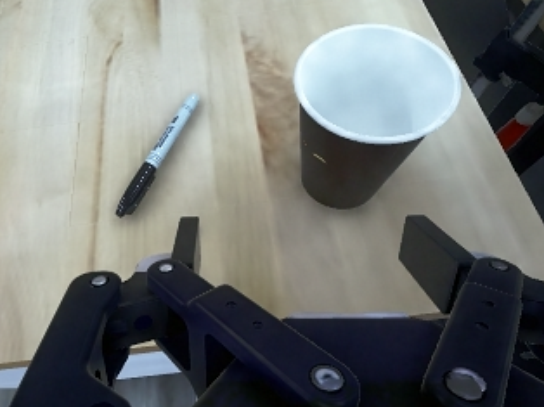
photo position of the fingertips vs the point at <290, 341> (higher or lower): higher
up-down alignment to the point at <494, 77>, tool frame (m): up: 0.040
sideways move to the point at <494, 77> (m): right: 0.291
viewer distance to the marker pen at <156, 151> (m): 0.313
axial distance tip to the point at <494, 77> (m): 0.319
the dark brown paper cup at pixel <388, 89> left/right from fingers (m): right: 0.079
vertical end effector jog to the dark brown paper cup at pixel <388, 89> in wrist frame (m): up: 0.047
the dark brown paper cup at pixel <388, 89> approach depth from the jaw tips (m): 0.112
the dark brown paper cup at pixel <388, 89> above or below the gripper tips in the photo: above
